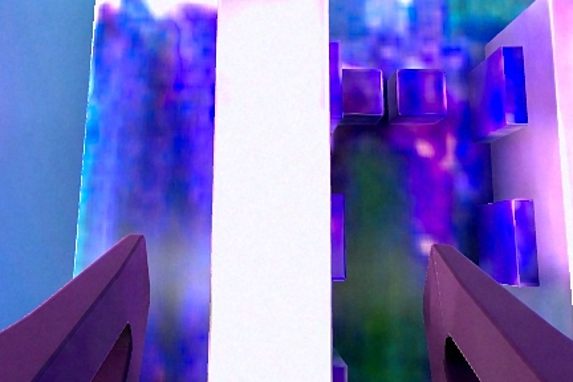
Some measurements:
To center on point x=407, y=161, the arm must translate right.
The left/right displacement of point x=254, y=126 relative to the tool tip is 6 millimeters to the left.
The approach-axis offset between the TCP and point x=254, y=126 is 8 millimeters.
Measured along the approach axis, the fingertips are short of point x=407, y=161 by 33 millimeters.
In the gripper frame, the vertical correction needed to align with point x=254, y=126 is 23 millimeters up.
